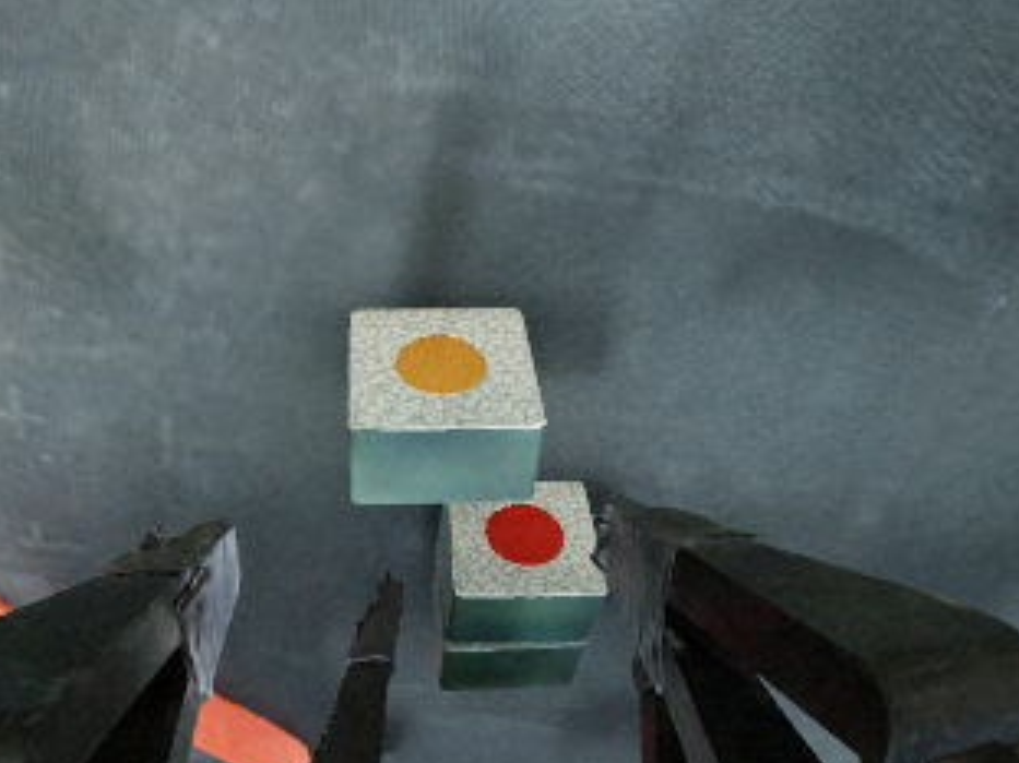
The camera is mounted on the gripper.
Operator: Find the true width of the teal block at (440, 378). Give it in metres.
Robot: 0.036m.
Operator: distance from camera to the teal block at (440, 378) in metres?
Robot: 0.174m.
